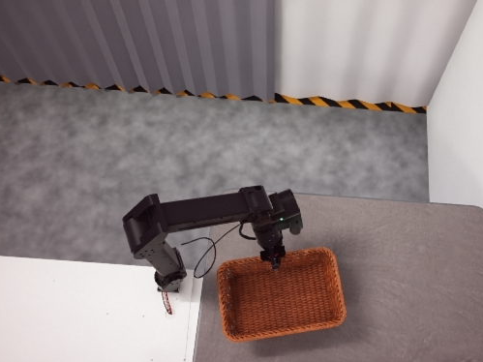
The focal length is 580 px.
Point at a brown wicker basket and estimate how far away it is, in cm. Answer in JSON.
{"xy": [242, 316], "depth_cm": 143.0}
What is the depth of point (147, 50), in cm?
234.3
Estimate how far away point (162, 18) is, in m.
2.15
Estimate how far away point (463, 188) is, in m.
2.01
